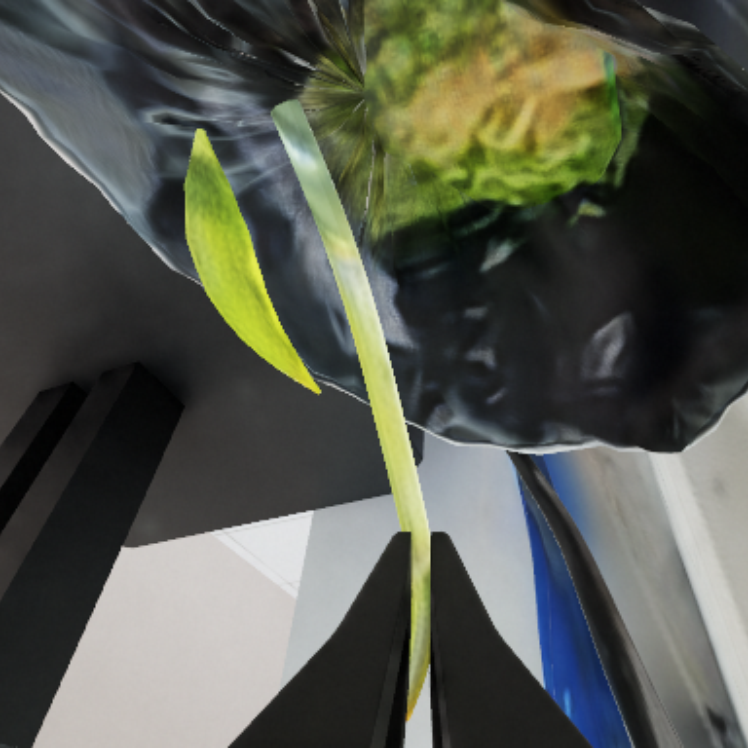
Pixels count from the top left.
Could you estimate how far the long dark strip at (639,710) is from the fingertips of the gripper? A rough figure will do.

44 cm

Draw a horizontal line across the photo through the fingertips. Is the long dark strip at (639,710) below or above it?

below

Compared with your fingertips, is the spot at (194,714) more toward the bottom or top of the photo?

bottom

